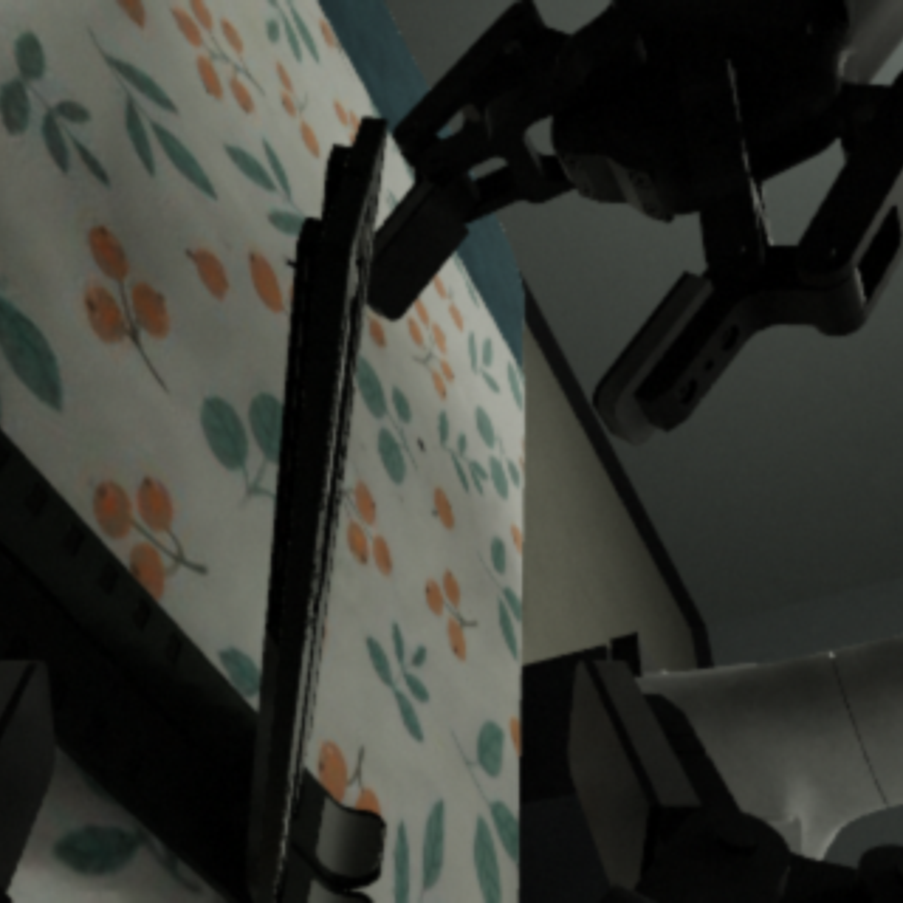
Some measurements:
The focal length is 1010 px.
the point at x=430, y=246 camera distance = 301 mm.
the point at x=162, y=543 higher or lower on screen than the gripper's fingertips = Higher.
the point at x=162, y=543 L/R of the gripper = Left.
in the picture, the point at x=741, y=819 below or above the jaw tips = Below.
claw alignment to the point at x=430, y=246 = 34 mm right / 51 mm up.
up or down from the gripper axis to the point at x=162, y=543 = Down.
